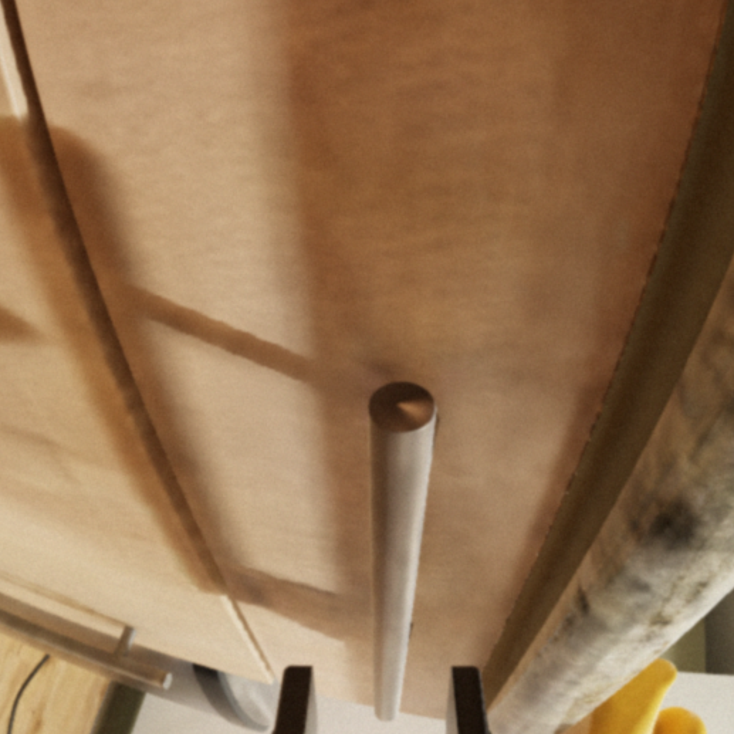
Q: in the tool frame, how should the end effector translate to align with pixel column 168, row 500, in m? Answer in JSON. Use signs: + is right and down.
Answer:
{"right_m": -0.072, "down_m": -0.018}
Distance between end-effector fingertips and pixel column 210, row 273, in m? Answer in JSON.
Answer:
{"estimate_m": 0.105}
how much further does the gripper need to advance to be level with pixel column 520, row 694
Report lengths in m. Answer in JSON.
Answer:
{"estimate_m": 0.055}
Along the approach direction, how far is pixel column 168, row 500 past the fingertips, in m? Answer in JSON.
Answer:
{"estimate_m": 0.069}
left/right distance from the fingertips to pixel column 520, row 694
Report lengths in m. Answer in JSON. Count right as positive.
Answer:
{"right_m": 0.050}
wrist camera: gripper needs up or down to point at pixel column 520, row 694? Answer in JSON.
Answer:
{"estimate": "down"}
